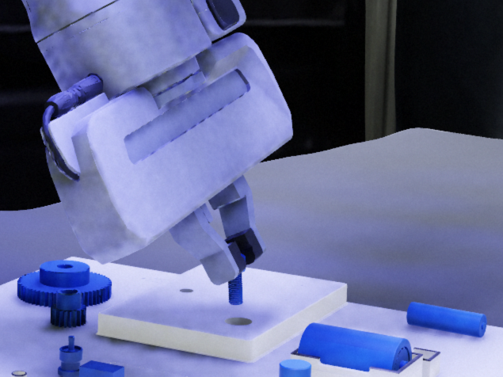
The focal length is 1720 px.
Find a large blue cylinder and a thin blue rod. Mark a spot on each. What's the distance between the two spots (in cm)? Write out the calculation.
Large blue cylinder: at (348, 342), depth ≈ 96.9 cm
Thin blue rod: at (451, 319), depth ≈ 108.9 cm
Difference in the image plane ≈ 7.2 cm
Depth difference = 108.9 - 96.9 = 12.0 cm
Straight-line distance = √(difference in the image plane² + depth difference²) = √(7.2² + 12.0²) = 14.0 cm
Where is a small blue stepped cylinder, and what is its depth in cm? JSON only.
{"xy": [70, 358], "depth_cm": 98.0}
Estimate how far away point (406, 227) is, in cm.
140.0
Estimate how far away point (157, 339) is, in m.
1.046
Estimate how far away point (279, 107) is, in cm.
104.4
